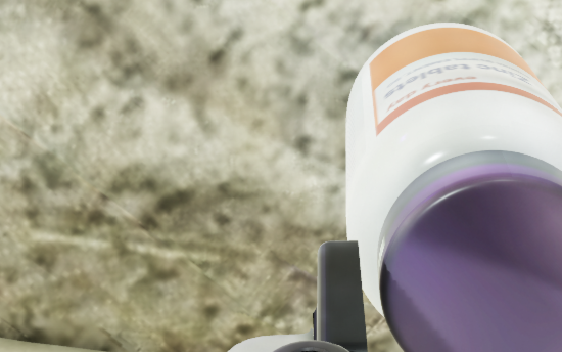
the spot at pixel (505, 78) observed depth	0.201 m
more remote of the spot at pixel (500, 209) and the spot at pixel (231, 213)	the spot at pixel (231, 213)
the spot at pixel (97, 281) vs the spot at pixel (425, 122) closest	the spot at pixel (425, 122)
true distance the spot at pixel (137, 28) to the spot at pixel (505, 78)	0.105 m
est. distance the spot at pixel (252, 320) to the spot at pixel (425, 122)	0.124 m
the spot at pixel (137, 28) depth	0.264 m
